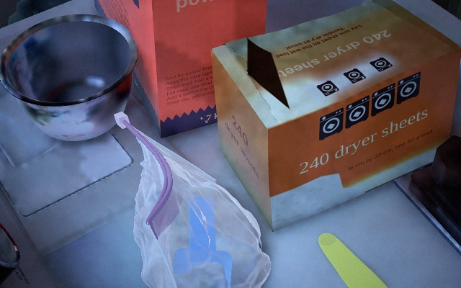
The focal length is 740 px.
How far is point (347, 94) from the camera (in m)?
0.56
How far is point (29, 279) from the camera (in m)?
0.54
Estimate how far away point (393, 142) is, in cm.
62.0
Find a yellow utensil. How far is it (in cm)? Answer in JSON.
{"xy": [353, 273], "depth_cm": 59.3}
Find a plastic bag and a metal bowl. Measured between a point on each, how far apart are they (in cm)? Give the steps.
Plastic bag: at (176, 248), depth: about 47.6 cm
Metal bowl: at (70, 88), depth: about 74.7 cm
Difference across the image: about 17.5 cm
Depth difference = 74.7 - 47.6 = 27.1 cm
Distance = sqrt(difference across the image^2 + depth difference^2) = sqrt(17.5^2 + 27.1^2) = 32.3 cm
